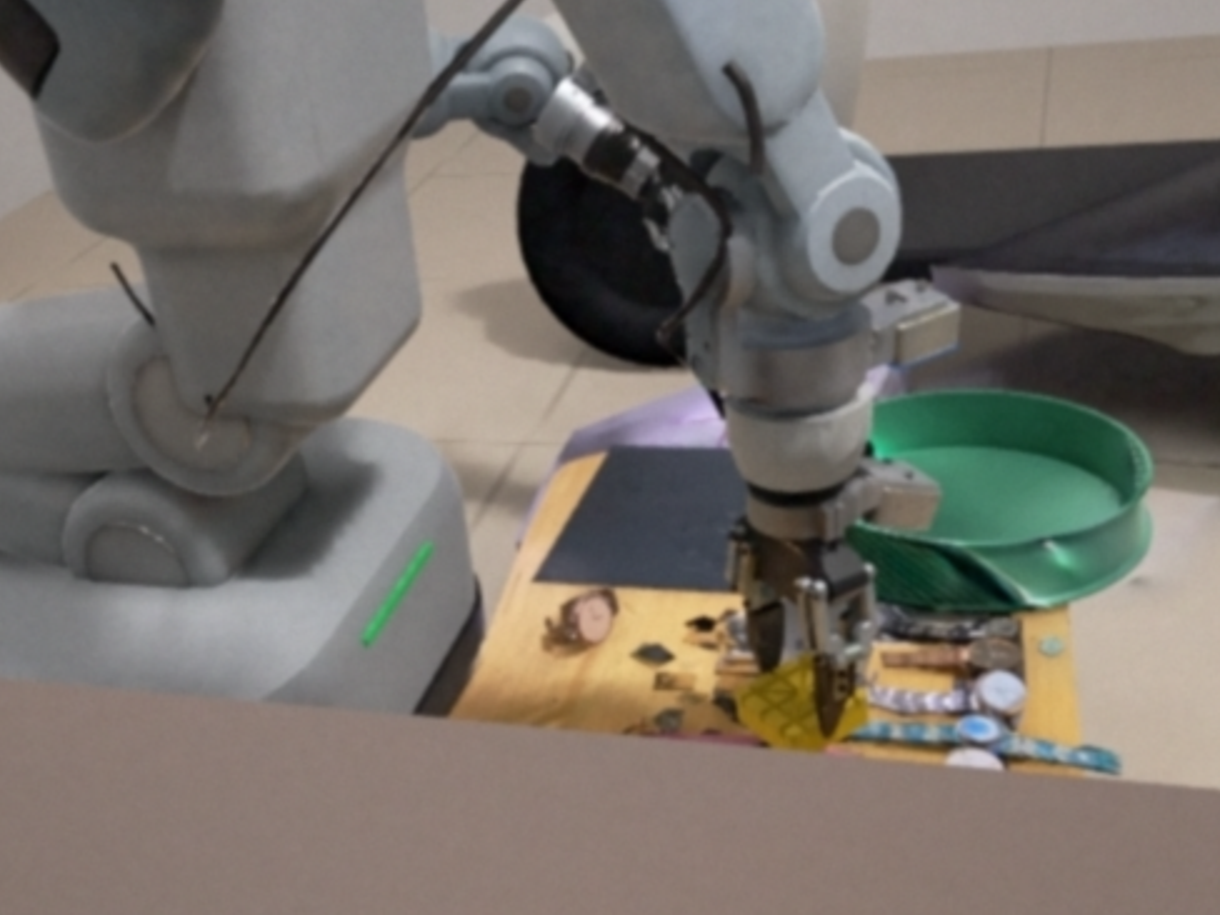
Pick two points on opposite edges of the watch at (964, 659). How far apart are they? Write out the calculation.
Actual span ~ 7.3 cm
Edges: (908, 667), (1021, 653)
Apparent span = sqrt((1021 - 908)**2 + (667 - 653)**2) = 114 px
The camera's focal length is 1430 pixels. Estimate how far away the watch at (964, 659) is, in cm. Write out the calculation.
Distance from the camera = focal length * actual span / apparent span = 1430 * 7.3 / 114 = 91.6 cm
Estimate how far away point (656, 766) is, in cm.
52.8
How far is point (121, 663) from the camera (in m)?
1.108
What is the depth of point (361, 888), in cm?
49.6
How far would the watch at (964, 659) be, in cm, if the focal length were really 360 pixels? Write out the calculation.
Distance from the camera = focal length * actual span / apparent span = 360 * 7.3 / 114 = 23.1 cm
